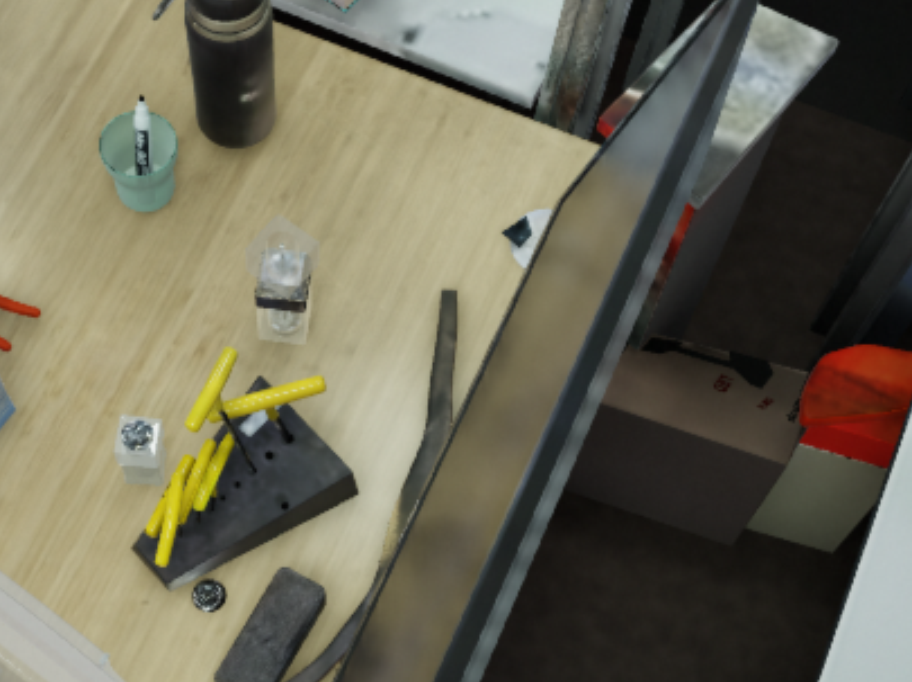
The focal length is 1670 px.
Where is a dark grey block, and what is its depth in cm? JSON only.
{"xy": [262, 651], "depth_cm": 146.7}
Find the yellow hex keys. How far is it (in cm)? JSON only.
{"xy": [244, 406], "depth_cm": 143.1}
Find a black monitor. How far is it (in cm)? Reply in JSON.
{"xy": [458, 476], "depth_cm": 133.9}
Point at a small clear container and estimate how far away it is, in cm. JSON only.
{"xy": [140, 437], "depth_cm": 149.0}
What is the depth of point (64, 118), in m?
1.72
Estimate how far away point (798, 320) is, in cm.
252.3
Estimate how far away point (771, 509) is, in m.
2.31
